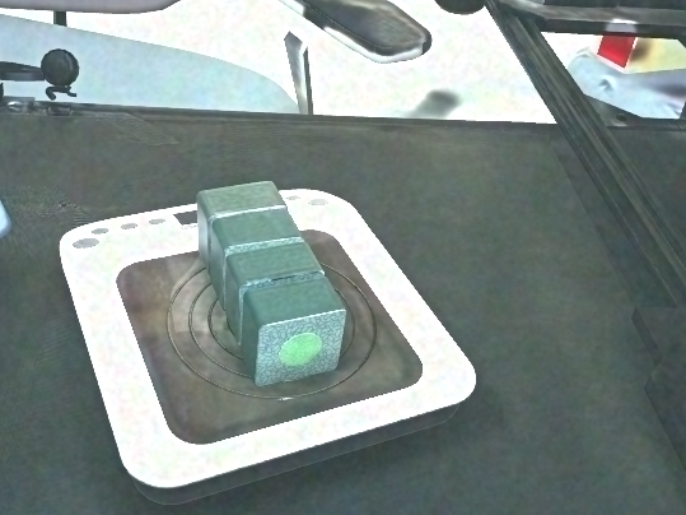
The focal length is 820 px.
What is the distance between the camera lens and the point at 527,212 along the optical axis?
0.517 meters

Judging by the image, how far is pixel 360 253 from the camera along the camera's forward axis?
0.411 m

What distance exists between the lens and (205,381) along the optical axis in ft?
1.095

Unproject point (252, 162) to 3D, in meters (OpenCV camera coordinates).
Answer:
(-0.058, -0.061, 0.526)

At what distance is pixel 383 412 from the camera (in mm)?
332

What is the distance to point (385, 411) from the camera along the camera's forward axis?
33.3cm

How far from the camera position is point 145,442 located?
1.007 ft

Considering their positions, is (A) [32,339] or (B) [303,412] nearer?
(B) [303,412]

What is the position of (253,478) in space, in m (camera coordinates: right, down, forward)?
(-0.035, 0.087, 0.319)

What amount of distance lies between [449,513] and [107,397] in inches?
5.83

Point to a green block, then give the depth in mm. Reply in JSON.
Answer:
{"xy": [238, 194], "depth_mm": 373}

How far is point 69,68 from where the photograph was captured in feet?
1.788

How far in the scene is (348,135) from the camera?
0.565 metres

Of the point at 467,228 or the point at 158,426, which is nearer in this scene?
the point at 158,426

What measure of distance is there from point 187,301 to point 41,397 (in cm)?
7.7

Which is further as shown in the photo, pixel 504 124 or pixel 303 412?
pixel 504 124

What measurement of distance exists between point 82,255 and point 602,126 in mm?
371

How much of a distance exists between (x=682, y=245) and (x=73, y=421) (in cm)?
34.5
